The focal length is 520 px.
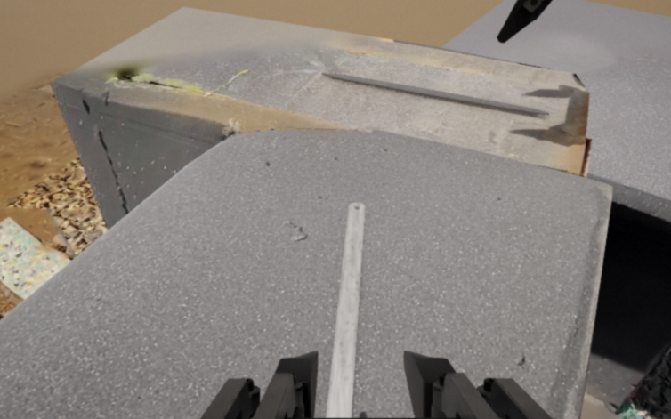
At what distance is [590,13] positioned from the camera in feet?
4.350

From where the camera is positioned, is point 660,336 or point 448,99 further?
point 660,336

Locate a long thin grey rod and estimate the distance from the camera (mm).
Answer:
(464, 98), 542 mm

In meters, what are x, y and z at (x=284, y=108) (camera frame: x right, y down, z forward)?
(-0.054, -0.106, 0.546)

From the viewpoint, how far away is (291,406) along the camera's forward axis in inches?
5.85

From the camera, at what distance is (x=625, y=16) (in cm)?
131.5

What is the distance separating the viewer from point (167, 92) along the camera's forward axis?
578mm

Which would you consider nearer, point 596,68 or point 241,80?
point 241,80

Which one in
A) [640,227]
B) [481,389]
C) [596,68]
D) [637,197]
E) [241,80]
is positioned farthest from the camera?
[596,68]

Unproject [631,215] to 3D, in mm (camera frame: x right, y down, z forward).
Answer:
(465, 10, 815)

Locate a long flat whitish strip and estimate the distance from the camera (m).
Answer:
(343, 374), 0.296 m

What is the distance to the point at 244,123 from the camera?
0.523 meters

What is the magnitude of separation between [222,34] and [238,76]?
140 millimetres

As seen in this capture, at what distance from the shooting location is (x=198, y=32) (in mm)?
720

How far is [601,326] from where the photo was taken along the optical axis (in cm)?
112.4

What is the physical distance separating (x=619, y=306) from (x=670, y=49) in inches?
23.68

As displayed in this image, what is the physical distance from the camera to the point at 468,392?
0.135 metres

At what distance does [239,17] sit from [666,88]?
85.3 cm

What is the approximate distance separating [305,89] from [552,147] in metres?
0.264
